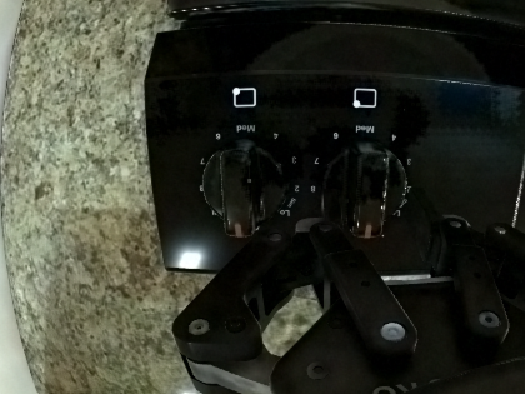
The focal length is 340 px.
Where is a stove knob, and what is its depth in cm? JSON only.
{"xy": [354, 163], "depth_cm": 18.3}
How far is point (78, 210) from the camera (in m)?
0.305
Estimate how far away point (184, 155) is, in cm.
20.7
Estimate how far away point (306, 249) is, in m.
0.122
